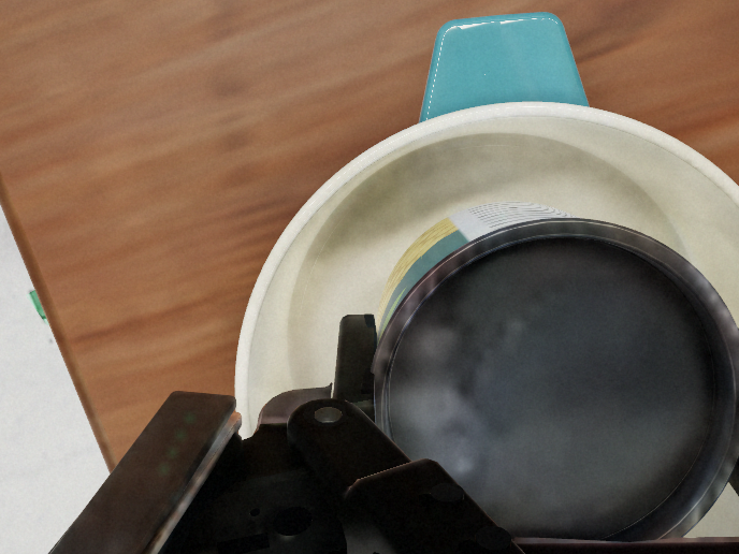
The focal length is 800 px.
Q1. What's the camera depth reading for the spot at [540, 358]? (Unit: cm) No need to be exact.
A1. 14 cm

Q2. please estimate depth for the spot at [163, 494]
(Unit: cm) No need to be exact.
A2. 10 cm

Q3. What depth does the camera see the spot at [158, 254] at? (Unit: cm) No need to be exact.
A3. 23 cm

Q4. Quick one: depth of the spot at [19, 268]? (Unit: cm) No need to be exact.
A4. 101 cm

